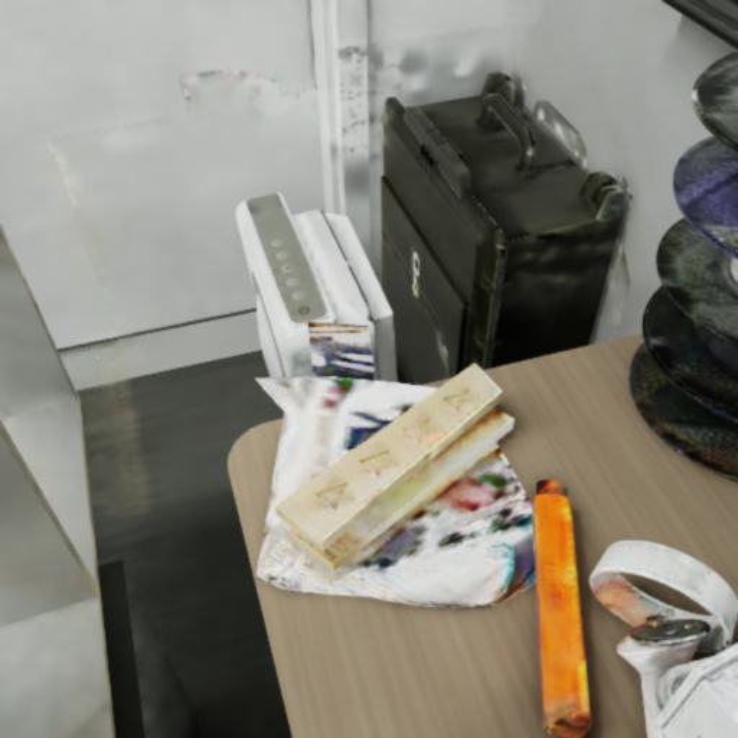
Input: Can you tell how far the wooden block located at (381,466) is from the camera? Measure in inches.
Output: I'd estimate 22.6 inches.
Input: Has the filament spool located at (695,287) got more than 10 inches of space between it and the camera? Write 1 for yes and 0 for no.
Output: 1
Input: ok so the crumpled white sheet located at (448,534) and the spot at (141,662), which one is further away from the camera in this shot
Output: The spot at (141,662) is further away.
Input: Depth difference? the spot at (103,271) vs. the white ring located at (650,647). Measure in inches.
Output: By about 45.9 inches.
